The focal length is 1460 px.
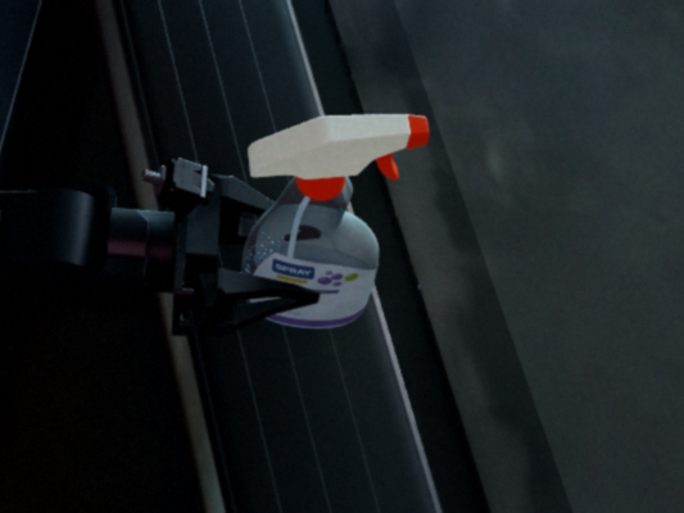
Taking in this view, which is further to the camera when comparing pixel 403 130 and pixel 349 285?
pixel 349 285

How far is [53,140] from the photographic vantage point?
57.21 inches

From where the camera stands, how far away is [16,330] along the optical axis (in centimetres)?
138.9

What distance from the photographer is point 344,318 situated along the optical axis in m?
1.068

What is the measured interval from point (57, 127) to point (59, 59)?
0.228 feet

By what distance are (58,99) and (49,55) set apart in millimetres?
70

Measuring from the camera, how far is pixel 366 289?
103.8cm

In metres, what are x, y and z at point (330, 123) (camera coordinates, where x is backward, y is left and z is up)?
(-0.884, 0.007, 0.081)

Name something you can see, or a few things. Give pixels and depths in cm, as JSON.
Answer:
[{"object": "clear spray bottle", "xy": [294, 248], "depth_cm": 98.2}]

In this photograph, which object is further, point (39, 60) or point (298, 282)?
point (39, 60)

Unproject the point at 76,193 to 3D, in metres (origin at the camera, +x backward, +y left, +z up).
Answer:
(-1.015, 0.184, 0.044)

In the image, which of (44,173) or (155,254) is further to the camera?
(44,173)

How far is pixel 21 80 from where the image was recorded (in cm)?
129.7

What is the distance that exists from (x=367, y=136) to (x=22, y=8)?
1.864ft

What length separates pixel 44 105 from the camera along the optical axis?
4.584 ft

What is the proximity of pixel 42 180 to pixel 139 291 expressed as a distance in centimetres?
46.2

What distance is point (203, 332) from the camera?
3.393 feet

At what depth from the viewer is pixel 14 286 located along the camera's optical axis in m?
1.020
